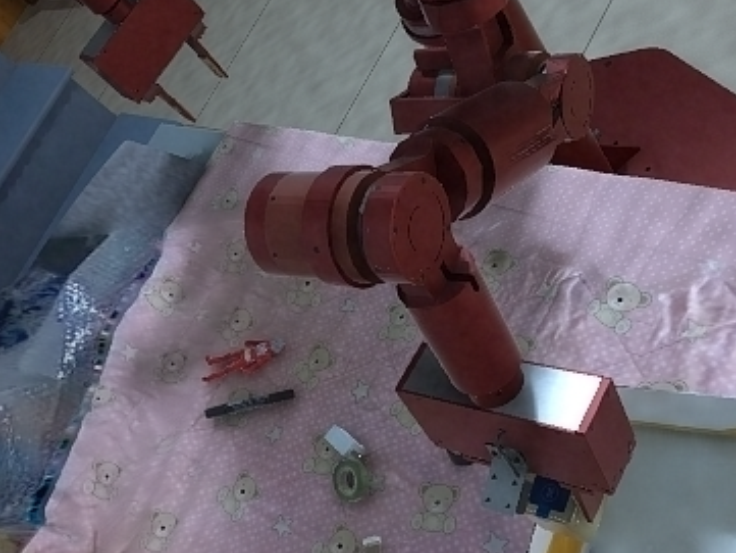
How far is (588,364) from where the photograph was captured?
0.911 m

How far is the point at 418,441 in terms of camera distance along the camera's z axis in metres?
0.984

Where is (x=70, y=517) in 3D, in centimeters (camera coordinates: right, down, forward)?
(-41.8, 34.2, 122.0)

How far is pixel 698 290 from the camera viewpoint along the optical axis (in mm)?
886

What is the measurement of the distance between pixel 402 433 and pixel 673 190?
40.7cm

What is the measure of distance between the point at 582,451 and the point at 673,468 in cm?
33.6

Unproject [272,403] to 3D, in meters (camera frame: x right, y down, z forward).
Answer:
(-0.124, 0.167, 1.128)

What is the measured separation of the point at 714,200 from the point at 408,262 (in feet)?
1.977

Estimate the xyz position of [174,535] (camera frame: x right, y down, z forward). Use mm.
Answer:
(-249, 336, 1108)

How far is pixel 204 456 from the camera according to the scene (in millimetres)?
1154

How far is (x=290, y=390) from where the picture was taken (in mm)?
1119

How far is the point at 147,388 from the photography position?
129.2 cm

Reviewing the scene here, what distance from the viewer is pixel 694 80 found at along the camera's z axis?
145.0cm

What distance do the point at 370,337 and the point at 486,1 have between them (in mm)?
550

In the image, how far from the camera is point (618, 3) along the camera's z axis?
1980mm

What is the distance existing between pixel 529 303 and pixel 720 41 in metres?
1.047

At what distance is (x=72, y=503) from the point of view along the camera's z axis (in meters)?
1.223
